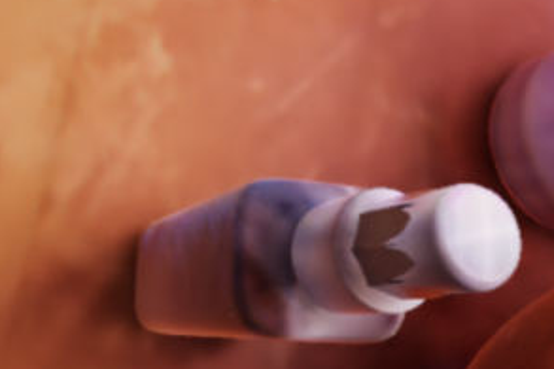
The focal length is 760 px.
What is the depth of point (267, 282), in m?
0.16
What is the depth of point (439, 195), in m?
0.13
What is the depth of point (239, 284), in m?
0.16
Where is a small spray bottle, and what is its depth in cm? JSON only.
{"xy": [180, 254], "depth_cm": 20.1}
